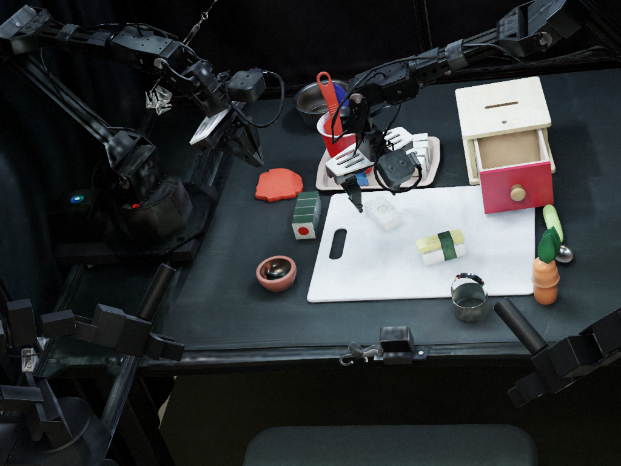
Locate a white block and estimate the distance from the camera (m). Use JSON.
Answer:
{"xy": [375, 207], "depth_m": 1.777}

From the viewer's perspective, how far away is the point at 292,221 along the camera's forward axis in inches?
70.05

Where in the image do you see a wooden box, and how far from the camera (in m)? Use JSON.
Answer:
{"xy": [506, 181], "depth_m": 1.684}

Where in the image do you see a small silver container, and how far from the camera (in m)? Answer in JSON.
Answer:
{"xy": [468, 314], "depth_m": 1.548}

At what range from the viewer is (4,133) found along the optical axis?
1.780 m

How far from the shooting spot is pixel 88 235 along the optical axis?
187.1cm

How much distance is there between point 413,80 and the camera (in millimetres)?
1554

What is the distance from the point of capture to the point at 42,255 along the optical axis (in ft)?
5.801

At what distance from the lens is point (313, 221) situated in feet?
5.839

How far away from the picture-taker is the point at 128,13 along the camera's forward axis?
2081 mm

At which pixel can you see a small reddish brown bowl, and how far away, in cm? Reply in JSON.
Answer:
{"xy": [273, 278], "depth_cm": 170.9}

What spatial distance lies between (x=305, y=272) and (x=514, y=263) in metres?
0.347

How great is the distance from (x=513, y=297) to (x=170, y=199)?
0.616 meters

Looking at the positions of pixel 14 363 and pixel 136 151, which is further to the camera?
pixel 136 151

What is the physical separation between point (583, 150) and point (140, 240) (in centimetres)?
80.3

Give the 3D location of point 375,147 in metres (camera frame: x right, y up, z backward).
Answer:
(0.103, 0.136, -1.641)

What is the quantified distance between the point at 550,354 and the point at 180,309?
2.350 ft

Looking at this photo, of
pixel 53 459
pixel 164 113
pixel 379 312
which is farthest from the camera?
pixel 164 113

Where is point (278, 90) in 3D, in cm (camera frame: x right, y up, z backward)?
(-6.8, 30.0, -215.8)

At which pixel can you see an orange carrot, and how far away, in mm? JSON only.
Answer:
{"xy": [540, 279], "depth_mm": 1521}

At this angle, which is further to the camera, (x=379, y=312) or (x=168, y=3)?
(x=168, y=3)

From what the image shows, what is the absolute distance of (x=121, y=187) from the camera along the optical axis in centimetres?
178.1

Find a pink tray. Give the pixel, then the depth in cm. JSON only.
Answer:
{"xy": [433, 166], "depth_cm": 185.8}
